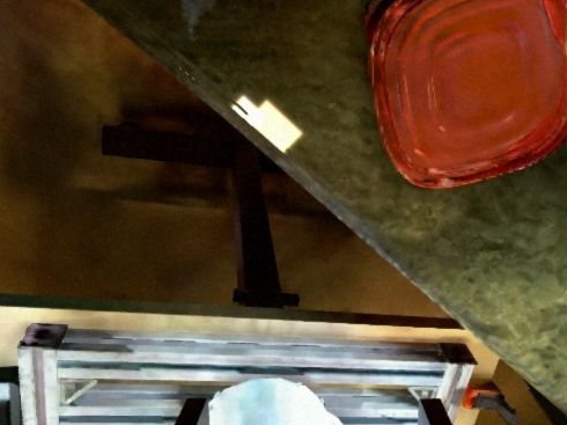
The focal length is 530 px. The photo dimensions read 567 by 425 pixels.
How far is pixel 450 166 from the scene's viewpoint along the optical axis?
41.8cm

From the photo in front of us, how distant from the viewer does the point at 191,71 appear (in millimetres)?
369

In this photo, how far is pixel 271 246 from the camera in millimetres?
821

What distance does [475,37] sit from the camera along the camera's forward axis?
371 mm

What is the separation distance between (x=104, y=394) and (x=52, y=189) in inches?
34.29

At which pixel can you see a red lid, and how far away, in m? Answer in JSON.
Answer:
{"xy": [481, 92], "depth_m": 0.389}

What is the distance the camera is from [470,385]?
0.660 meters

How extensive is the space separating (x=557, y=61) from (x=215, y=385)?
0.504m

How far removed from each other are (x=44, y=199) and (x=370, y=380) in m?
1.053

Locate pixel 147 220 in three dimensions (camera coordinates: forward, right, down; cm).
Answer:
(142.2, -35.9, 2.1)

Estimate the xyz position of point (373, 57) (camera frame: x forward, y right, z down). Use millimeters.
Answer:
(366, 63, -108)

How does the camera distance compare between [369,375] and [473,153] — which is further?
[369,375]

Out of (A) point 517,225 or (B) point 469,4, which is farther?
(A) point 517,225

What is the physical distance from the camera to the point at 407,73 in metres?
0.379

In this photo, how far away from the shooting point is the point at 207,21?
356 millimetres

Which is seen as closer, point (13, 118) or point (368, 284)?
point (13, 118)

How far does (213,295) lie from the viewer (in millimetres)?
1549

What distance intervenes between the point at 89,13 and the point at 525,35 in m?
1.057
